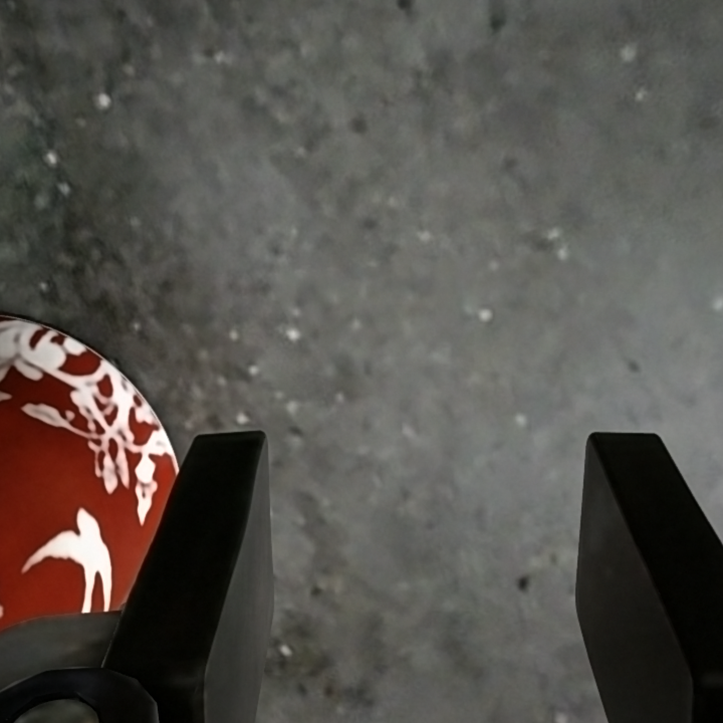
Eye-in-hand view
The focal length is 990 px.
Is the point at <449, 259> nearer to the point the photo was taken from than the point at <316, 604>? Yes.
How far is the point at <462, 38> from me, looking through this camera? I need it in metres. 0.21m.
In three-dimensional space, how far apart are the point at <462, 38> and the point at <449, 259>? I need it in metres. 0.05m.
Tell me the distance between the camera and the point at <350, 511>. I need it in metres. 0.26m.
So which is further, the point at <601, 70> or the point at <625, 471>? The point at <601, 70>.
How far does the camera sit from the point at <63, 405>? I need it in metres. 0.24m.
